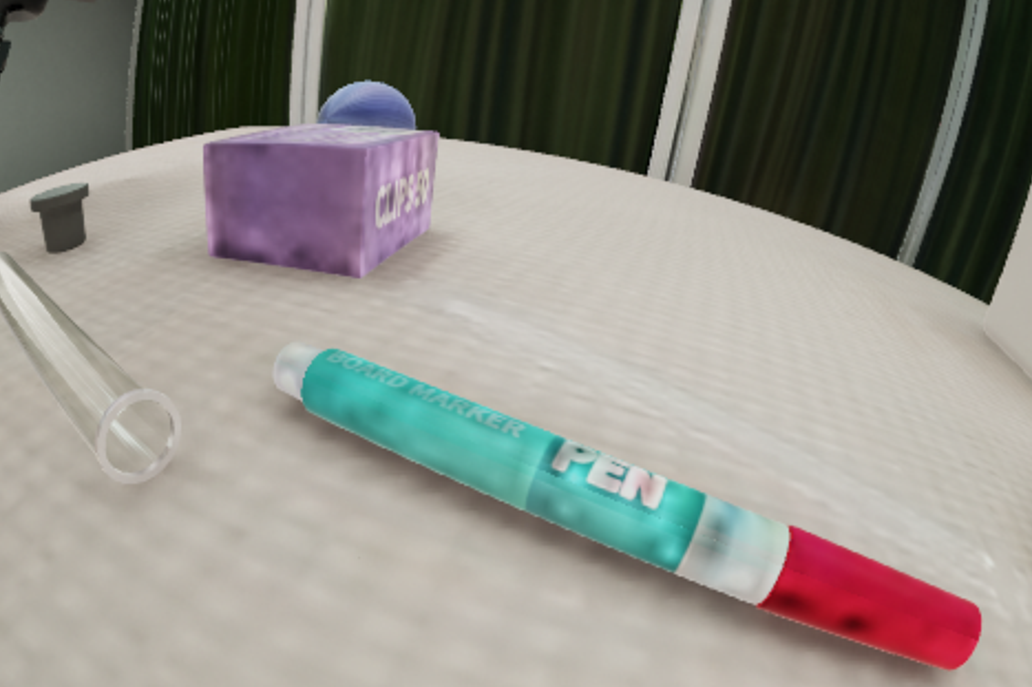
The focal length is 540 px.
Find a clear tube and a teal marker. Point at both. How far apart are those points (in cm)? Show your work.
Clear tube: at (100, 387), depth ≈ 7.8 cm
Teal marker: at (513, 469), depth ≈ 8.6 cm
Difference in the image plane ≈ 7.8 cm
Depth difference = 8.6 - 7.8 = 0.8 cm
Straight-line distance = sqrt(difference in the image plane^2 + depth difference^2) = sqrt(7.8^2 + 0.8^2) = 7.8 cm
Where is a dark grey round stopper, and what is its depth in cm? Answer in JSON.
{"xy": [65, 233], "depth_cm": 16.5}
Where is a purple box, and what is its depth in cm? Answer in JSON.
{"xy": [383, 202], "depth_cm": 16.7}
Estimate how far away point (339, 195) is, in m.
0.152
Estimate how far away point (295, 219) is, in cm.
15.9
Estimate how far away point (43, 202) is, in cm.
14.9
